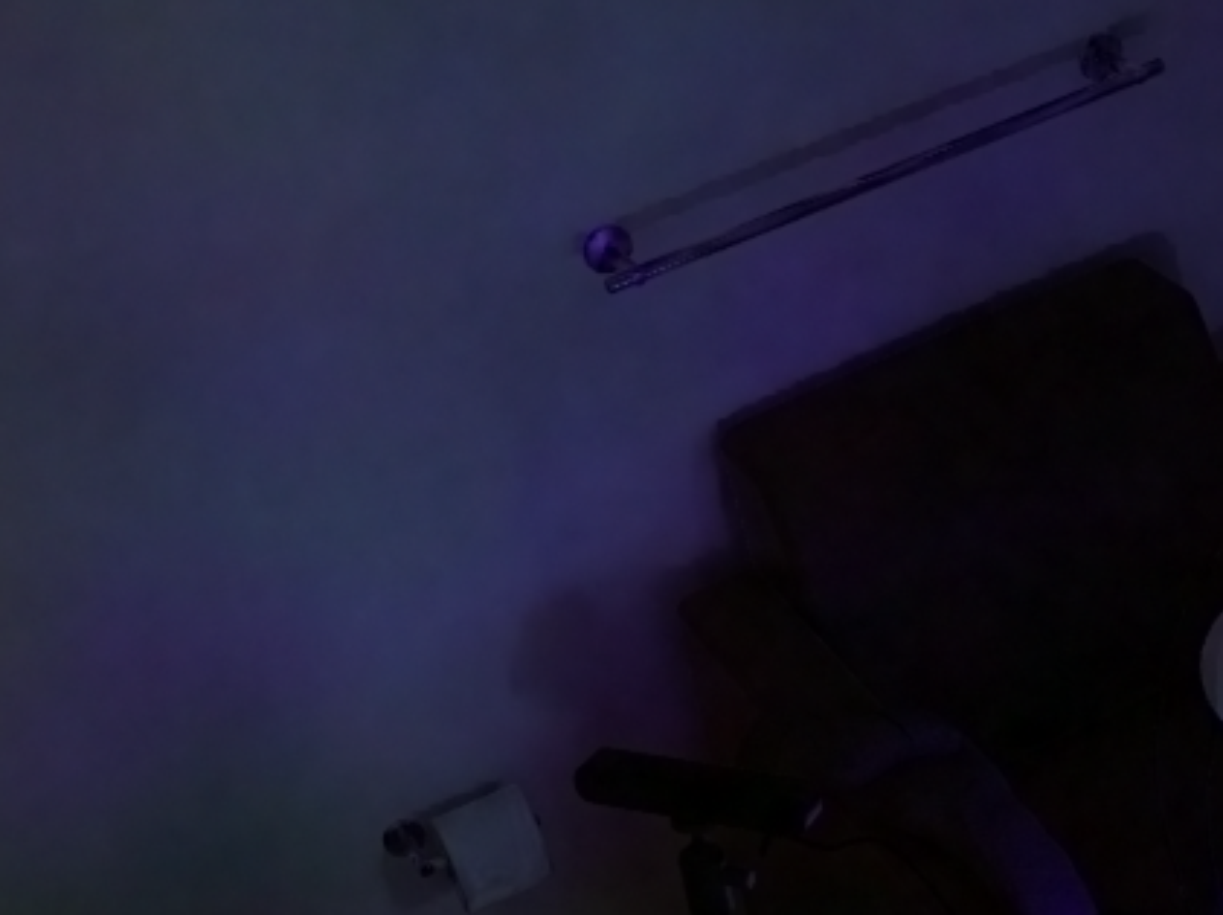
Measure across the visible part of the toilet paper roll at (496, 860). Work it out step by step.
Actual size ~ 11.3 cm
Edge pixels: (471, 802), (512, 894)
Apparent size = sqrt((512 - 471)**2 + (894 - 802)**2) = 101 px
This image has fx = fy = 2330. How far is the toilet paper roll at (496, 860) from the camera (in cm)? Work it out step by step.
Distance from the camera = focal length * actual size / apparent size = 2330 * 11.3 / 101 = 260.7 cm
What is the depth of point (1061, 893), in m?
2.090
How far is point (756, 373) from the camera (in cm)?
259.4
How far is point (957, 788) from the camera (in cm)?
221.5
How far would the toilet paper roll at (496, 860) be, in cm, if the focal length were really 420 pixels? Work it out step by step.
Distance from the camera = focal length * actual size / apparent size = 420 * 11.3 / 101 = 47.0 cm
